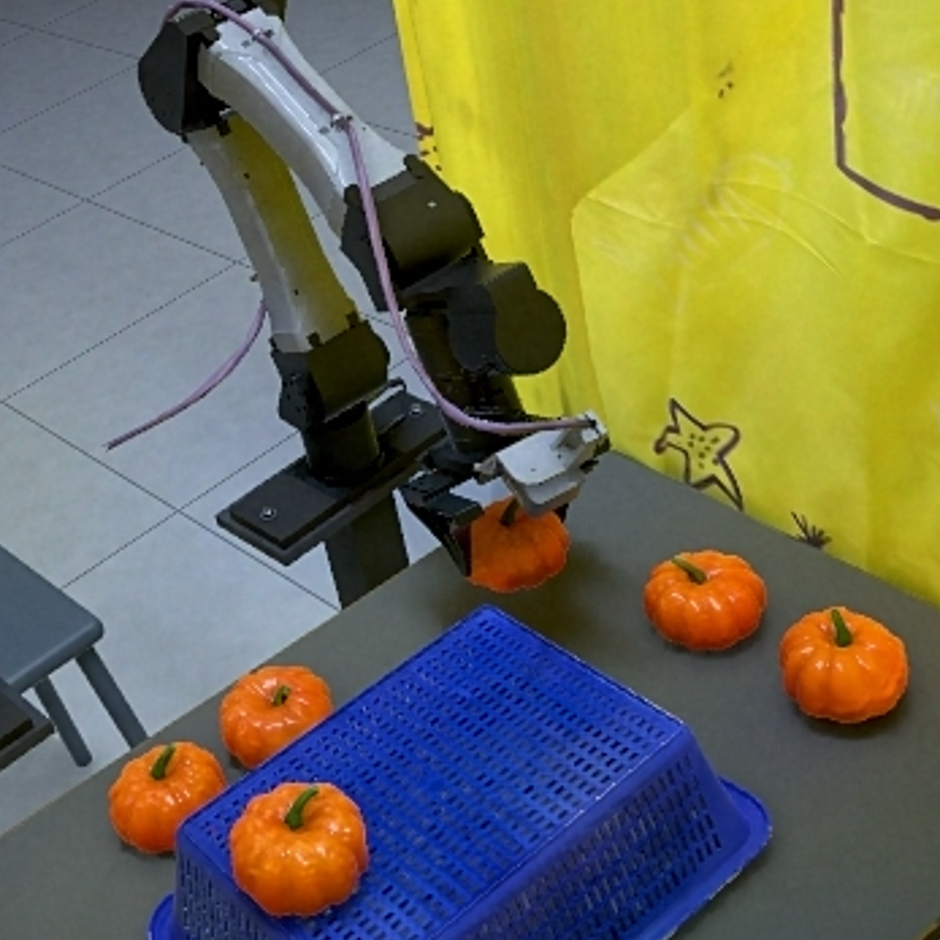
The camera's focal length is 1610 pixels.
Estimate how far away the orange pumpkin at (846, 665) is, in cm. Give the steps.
True size ≈ 7.9 cm
Endpoints: (780, 665), (906, 665)
Apparent size = 906 − 780 = 126 px
Depth = focal length × true size / apparent size = 1610 × 7.9 / 126 = 100.9 cm
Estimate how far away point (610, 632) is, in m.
1.19
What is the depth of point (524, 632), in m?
1.07
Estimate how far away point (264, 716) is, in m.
1.14
